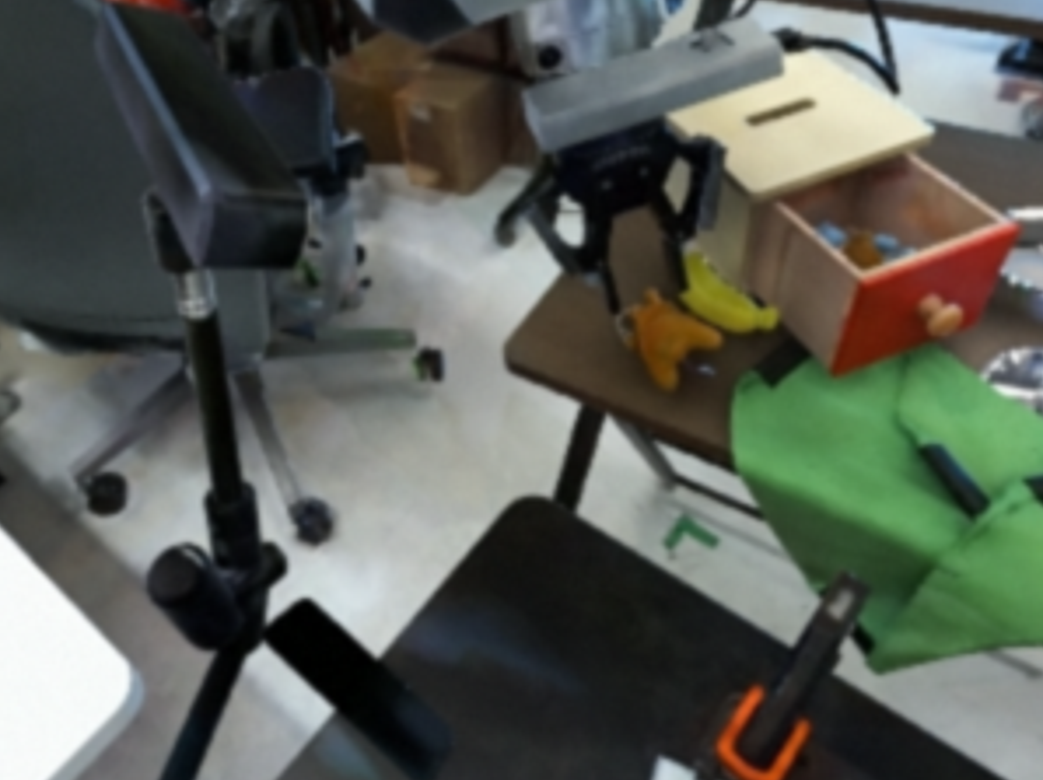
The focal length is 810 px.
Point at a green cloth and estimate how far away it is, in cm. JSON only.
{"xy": [915, 435], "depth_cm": 51.3}
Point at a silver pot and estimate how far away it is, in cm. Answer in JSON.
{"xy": [1041, 264], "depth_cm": 61.8}
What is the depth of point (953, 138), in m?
0.742
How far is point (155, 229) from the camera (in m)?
0.320
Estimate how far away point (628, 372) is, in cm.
59.2
